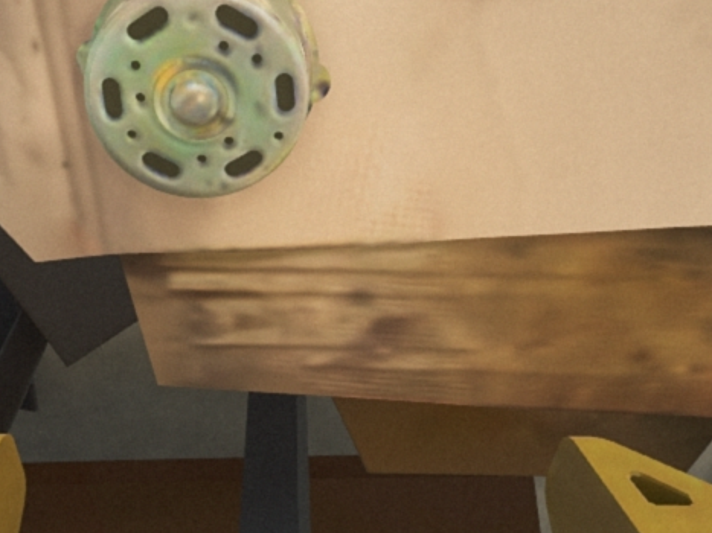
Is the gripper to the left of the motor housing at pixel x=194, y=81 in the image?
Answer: no
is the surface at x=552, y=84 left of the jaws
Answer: no
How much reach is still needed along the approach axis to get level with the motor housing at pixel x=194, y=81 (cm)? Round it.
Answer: 16
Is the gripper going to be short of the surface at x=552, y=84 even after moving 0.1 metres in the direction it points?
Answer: yes
